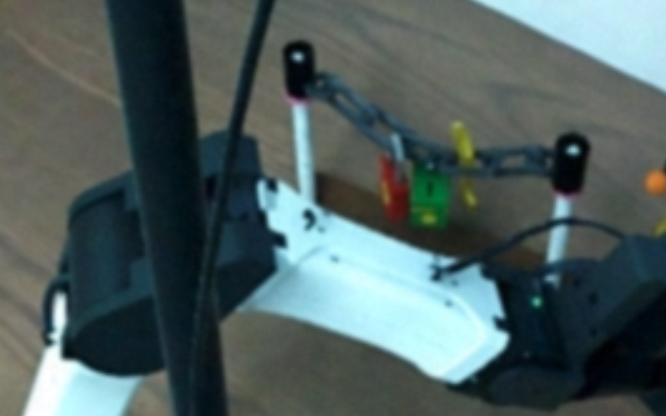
How far from the padlock at (x=391, y=166) is the chain at (x=301, y=83) (cm)? No need to be exact. Answer in a sentence.
A string stretched from the chain at (x=301, y=83) to the padlock at (x=391, y=166) would measure 11 cm.

Find which of the point at (x=299, y=271) and the chain at (x=301, y=83) lies farther from the camera. Answer in a sentence.
Between the point at (x=299, y=271) and the chain at (x=301, y=83), the more distant from the lens is the chain at (x=301, y=83).

Give the depth of the padlock at (x=391, y=166) relative to the camera. Answer in cm. No need to be exact. Answer in a sentence.
From where the picture was taken, the padlock at (x=391, y=166) is about 115 cm away.

need distance the point at (x=574, y=159) to the point at (x=411, y=61)
Answer in cm. No need to be exact. Answer in a sentence.
The point at (x=574, y=159) and the point at (x=411, y=61) are 40 cm apart.

